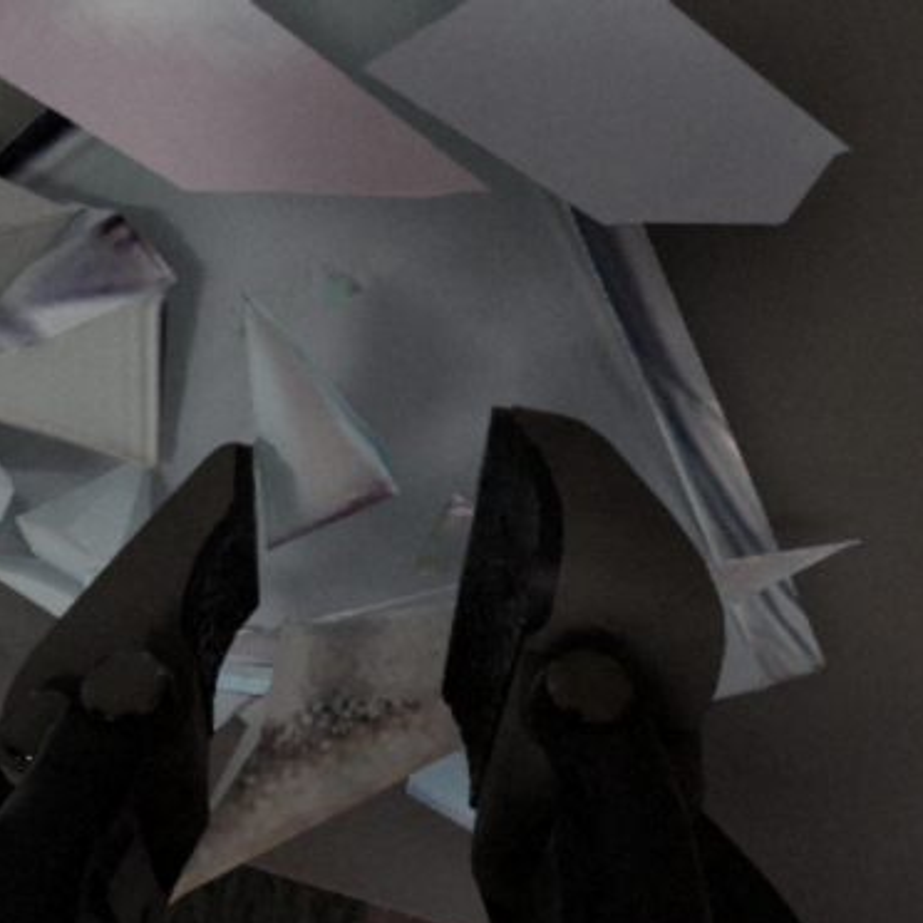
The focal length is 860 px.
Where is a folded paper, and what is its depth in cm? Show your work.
Pixel: (294, 432)
Endpoints: (243, 306), (338, 520)
Size in pixels = sqrt((338 - 243)^2 + (520 - 306)^2) = 234 px
True size ≈ 3.2 cm
Depth = focal length * true size / size in pixels = 860 * 3.2 / 234 = 11.8 cm
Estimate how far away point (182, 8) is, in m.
0.097
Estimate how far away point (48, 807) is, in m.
0.070
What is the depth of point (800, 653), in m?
0.228
